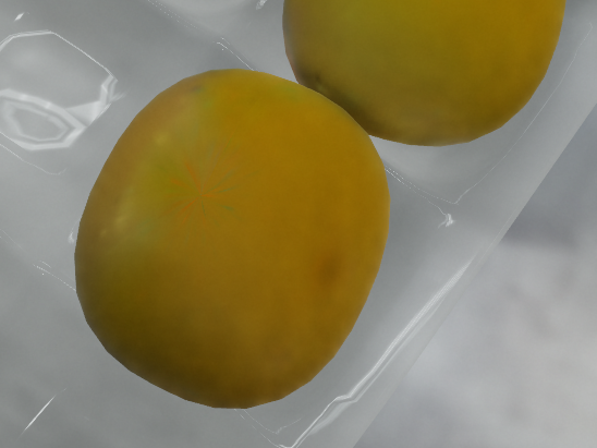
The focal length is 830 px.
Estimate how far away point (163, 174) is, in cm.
11.8
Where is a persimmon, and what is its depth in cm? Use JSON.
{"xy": [180, 278], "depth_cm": 11.4}
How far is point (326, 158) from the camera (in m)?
0.120
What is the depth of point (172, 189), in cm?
11.7
